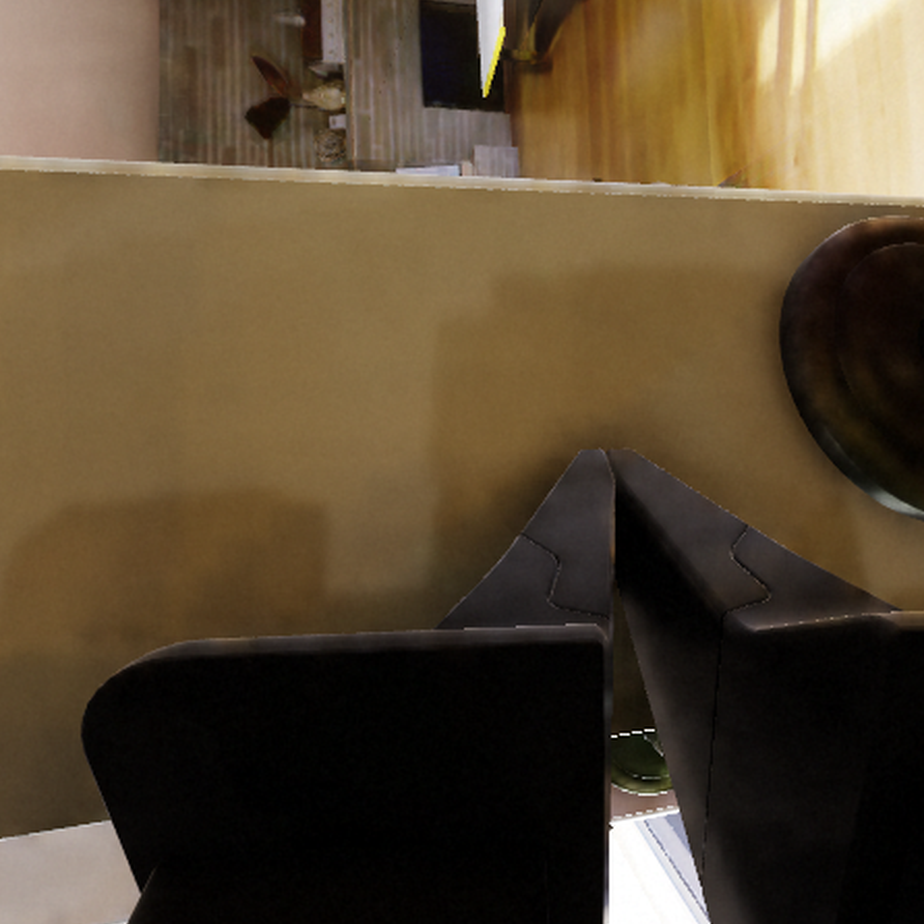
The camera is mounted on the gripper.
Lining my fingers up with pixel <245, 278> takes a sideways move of 62 mm left.
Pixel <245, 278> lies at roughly 114 mm from the camera.
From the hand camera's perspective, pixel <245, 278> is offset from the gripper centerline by 31 mm up.
